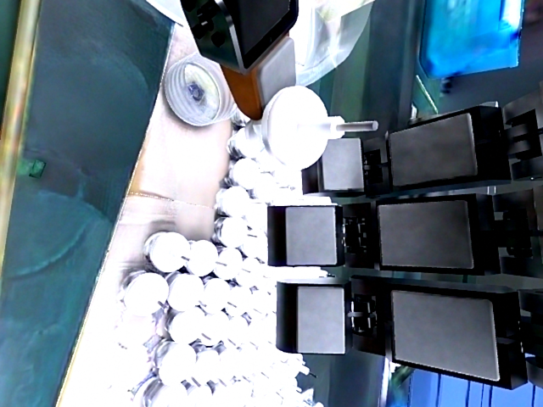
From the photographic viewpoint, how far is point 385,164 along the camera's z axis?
13.9 cm

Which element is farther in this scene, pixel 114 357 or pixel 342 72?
pixel 342 72

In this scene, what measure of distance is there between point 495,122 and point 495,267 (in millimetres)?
59

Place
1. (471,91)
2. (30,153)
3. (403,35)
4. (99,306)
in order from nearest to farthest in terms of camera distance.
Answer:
(30,153), (99,306), (403,35), (471,91)

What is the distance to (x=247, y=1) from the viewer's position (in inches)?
2.93

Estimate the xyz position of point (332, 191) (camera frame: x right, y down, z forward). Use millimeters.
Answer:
(30, -6, 131)

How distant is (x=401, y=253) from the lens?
11.0 cm

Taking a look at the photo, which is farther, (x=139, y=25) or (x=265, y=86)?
(x=139, y=25)

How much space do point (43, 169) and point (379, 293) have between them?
9.44 inches

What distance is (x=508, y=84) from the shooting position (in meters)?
1.323

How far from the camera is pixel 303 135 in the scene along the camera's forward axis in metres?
0.112

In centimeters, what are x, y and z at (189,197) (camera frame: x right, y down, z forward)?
(-8.8, -0.6, 28.0)

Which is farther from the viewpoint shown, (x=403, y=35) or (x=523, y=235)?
(x=403, y=35)

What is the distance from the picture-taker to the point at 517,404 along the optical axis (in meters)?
1.075

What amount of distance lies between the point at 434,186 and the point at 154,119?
0.237 m

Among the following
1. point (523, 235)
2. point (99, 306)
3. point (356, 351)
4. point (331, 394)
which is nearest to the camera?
point (523, 235)

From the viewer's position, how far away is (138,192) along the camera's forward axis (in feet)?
0.795

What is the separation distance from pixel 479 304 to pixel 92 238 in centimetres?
26.0

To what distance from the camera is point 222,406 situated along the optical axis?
11.39 inches

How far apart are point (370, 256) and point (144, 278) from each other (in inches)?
7.53

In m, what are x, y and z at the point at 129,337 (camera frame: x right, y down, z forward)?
(-0.133, 0.125, 0.245)

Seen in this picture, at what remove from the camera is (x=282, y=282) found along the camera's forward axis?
0.115 m
